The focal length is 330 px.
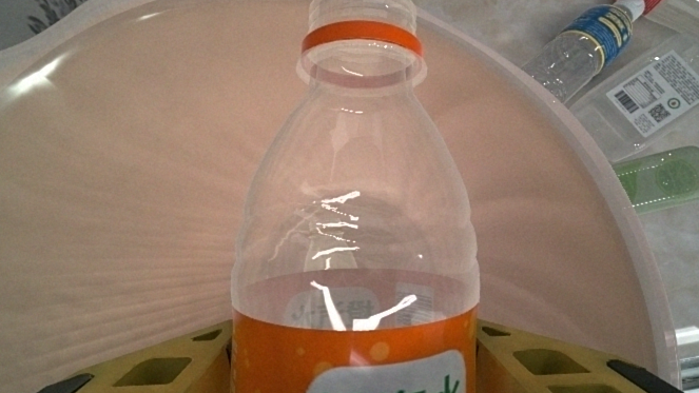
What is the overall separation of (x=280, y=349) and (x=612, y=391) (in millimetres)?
57

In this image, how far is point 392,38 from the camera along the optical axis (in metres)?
0.069

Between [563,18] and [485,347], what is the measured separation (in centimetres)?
49.0

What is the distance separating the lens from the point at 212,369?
66mm

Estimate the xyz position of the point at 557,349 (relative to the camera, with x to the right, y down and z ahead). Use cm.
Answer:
(4.4, 3.2, 6.7)

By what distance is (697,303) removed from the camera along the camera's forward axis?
336mm

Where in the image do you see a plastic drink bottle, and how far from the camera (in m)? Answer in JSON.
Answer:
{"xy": [563, 73], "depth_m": 0.336}

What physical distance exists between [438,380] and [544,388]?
0.059 ft

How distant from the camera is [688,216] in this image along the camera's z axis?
0.352m

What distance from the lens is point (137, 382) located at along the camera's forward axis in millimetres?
66

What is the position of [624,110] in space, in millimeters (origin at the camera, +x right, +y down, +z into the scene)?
(285, -88, 332)

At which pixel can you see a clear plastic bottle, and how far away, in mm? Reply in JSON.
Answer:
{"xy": [653, 83], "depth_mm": 332}

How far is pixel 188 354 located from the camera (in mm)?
69

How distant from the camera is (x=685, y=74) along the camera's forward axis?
329 millimetres

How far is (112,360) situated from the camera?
67mm
